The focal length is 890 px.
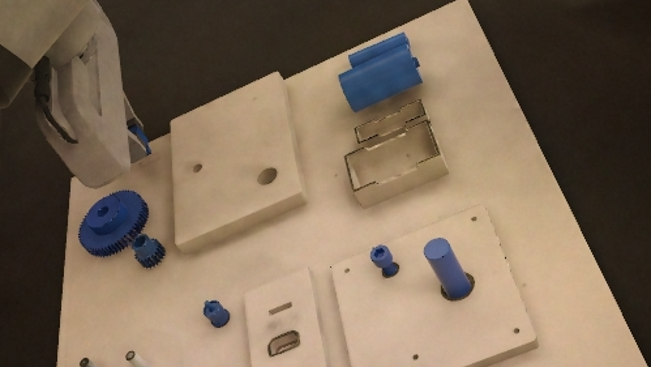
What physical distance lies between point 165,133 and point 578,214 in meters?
0.394

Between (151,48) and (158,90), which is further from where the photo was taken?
(151,48)

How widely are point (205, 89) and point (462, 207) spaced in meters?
0.320

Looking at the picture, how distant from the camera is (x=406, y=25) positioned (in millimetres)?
748

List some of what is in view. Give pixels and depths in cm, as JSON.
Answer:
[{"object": "small blue gear", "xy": [145, 246], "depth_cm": 67.5}, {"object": "small blue fastener", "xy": [376, 255], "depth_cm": 56.7}, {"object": "large blue gear", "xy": [95, 235], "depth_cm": 72.3}, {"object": "large blue cylinder", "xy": [401, 63], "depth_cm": 67.2}]

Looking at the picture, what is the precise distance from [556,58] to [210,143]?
0.920 ft

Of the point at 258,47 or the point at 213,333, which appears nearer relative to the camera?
the point at 213,333

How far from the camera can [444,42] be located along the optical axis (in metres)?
0.713

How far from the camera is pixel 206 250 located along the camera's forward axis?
673mm

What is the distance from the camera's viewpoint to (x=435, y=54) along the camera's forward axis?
70.9cm

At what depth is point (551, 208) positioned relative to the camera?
56.7 centimetres

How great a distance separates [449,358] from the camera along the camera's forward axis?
0.517 m

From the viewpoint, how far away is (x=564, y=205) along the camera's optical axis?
0.564 meters

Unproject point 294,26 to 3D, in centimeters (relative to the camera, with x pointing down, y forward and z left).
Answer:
(-14.5, 82.9, 2.9)

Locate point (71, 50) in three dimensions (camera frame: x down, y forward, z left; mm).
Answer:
(-97, 645, 185)

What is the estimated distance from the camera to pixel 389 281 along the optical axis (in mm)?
571

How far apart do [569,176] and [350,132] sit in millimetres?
179

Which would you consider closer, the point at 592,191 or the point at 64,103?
the point at 592,191
